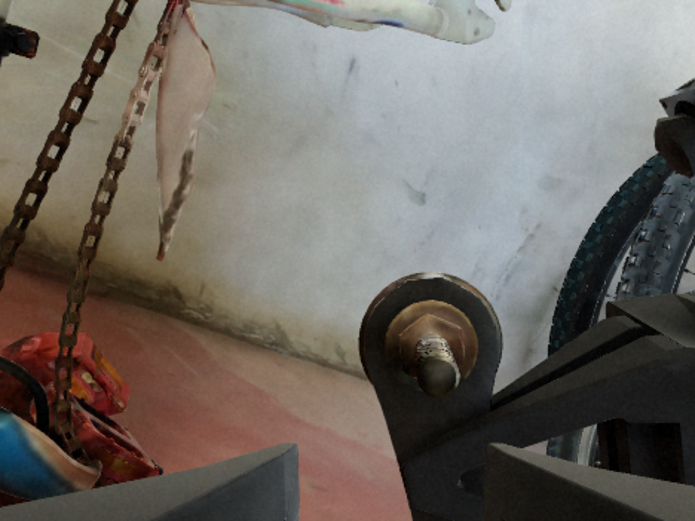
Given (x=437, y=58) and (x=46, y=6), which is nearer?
(x=46, y=6)

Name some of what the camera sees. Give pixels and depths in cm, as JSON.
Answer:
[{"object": "metal bike component", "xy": [423, 348], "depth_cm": 16.3}]

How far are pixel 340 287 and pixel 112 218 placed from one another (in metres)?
0.342

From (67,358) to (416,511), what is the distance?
0.275 meters

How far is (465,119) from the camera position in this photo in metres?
1.012

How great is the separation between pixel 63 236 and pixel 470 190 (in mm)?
593

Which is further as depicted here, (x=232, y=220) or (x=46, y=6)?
(x=232, y=220)

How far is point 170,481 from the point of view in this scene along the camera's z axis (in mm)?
69

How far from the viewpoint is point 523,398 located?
18.2 centimetres

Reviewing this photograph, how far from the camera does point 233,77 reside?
83.8 centimetres

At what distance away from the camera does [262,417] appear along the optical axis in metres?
0.718

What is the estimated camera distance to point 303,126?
900 mm

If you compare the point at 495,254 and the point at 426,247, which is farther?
the point at 495,254

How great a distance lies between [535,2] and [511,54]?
83mm

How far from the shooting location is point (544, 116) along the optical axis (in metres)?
1.079

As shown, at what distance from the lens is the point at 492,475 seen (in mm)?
105

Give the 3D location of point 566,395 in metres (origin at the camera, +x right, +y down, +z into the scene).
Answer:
(0.057, 0.035, 0.170)

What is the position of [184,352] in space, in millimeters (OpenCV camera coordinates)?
(-189, 107, 791)
